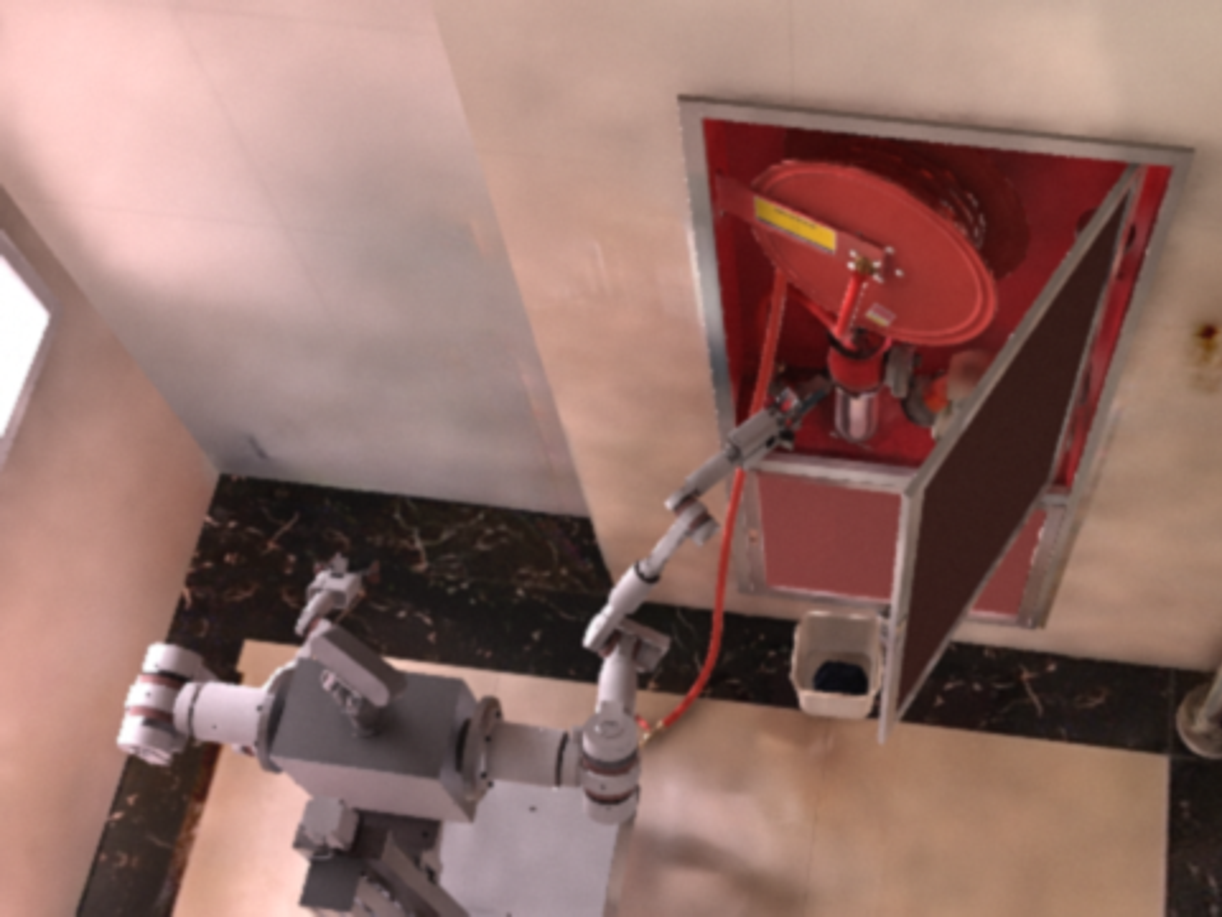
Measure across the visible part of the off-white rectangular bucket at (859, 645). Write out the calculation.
Actual span ≈ 24.0 cm
Edge pixels: (832, 715), (842, 614)
Apparent span = √((842 − 832)² + (715 − 614)²) = 101 px
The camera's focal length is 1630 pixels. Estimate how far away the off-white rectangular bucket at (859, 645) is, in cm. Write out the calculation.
Distance from the camera = focal length × actual span ÷ apparent span = 1630 × 24.0 ÷ 101 = 387.3 cm
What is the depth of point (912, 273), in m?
2.488
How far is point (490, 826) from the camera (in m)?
3.370
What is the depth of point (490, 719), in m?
2.575
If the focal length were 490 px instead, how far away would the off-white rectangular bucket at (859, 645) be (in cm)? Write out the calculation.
Distance from the camera = focal length × actual span ÷ apparent span = 490 × 24.0 ÷ 101 = 116.4 cm
